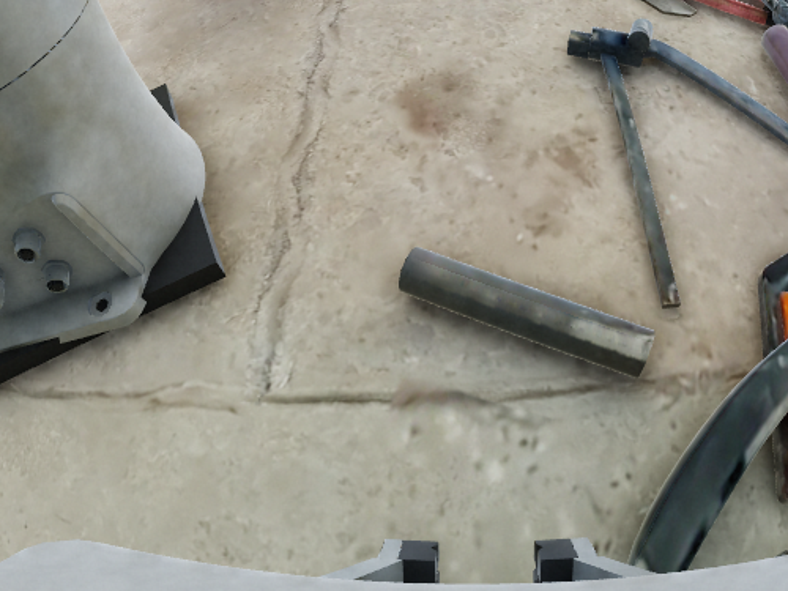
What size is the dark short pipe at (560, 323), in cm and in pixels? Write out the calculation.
True size ≈ 12.7 cm
Edges: (402, 268), (649, 355)
Size in the image = sqrt((649 - 402)^2 + (355 - 268)^2) = 262 px
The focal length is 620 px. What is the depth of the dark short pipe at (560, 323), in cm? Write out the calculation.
Distance = focal length * true size / size in the image = 620 * 12.7 / 262 = 30.1 cm
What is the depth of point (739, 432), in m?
0.243
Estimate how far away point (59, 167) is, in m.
0.243
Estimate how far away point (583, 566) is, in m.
0.133
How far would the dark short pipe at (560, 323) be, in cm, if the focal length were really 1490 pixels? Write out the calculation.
Distance = focal length * true size / size in the image = 1490 * 12.7 / 262 = 72.2 cm
